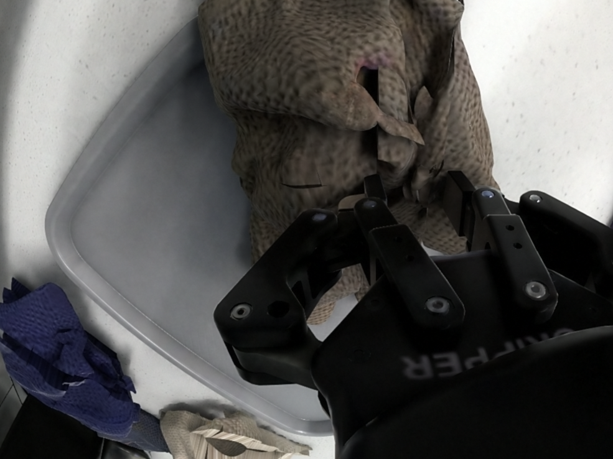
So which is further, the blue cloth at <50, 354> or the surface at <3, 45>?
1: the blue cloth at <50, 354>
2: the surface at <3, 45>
1

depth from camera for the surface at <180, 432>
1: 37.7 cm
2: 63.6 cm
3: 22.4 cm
1

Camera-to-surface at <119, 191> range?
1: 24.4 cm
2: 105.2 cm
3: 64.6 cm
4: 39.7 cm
1

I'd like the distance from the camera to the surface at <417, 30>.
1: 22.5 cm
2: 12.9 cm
2

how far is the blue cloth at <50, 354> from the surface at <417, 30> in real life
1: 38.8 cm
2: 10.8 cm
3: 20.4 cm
1

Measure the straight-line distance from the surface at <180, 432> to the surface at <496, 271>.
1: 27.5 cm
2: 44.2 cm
2

